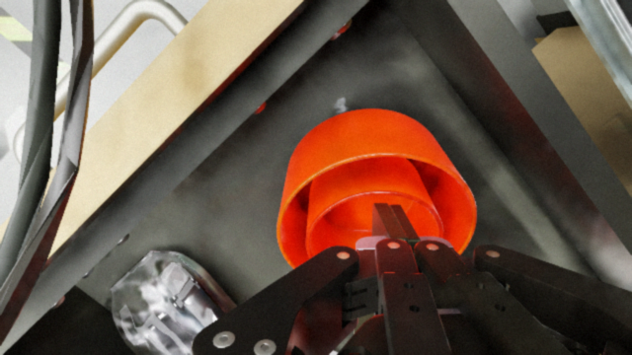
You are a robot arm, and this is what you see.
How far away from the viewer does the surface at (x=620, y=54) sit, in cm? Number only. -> 19.5
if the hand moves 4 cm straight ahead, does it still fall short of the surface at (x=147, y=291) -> nope
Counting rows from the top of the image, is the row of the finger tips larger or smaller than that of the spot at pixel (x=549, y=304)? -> smaller
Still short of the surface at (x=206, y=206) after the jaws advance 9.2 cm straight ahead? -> nope
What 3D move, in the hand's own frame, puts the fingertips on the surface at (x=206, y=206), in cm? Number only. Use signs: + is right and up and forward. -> -9.7, -1.2, 4.9
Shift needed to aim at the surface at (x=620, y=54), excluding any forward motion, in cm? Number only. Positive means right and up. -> 13.1, 7.5
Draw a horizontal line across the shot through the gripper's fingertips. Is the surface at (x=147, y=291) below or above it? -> below
